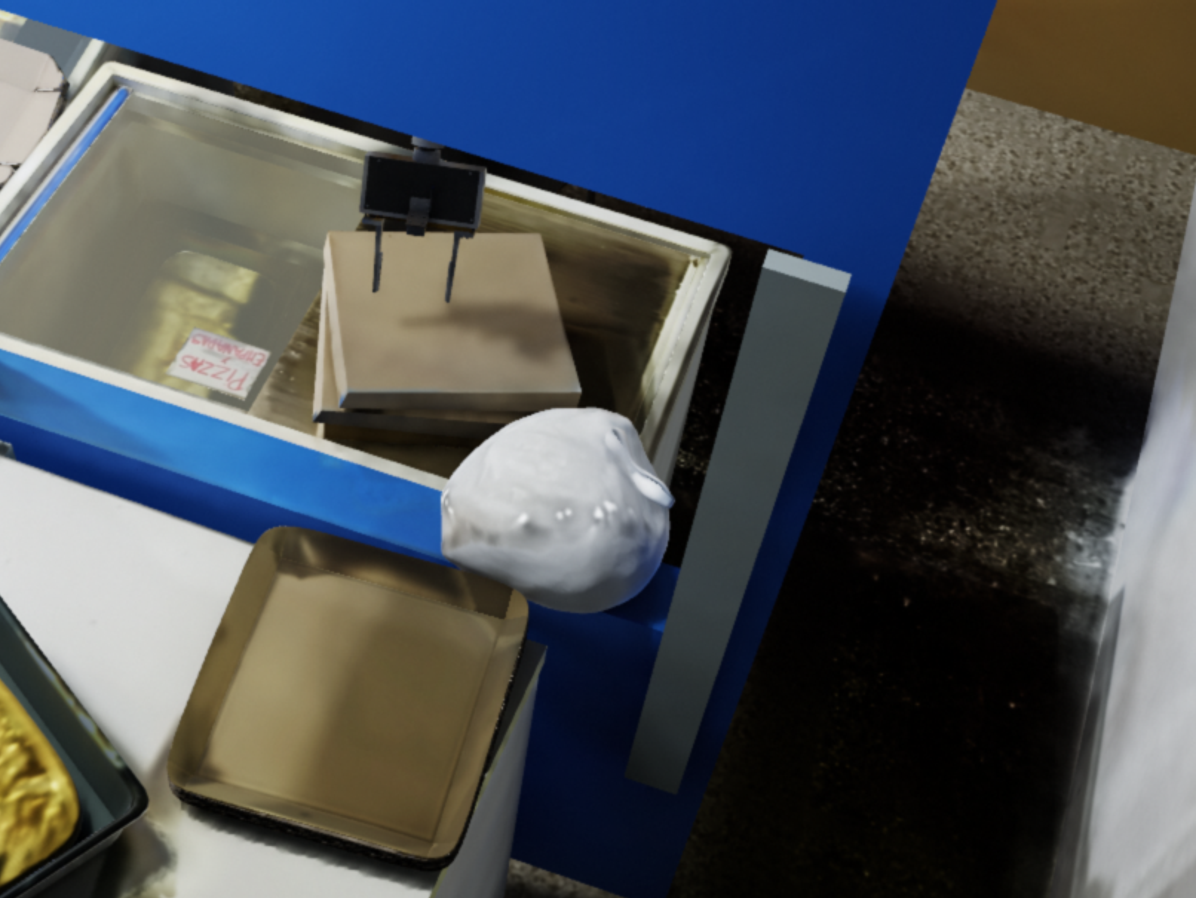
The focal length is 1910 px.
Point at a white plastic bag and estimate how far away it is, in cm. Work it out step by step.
Location: (555, 506)
Edges: (466, 458), (666, 549)
Apparent span = sqrt((666 - 466)**2 + (549 - 458)**2) = 220 px
Actual span ~ 28.3 cm
Distance from the camera = focal length * actual span / apparent span = 1910 * 28.3 / 220 = 245.7 cm
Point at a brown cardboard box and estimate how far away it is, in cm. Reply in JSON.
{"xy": [327, 401], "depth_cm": 258.8}
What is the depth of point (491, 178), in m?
3.037
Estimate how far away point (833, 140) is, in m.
1.665
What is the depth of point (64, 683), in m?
2.288
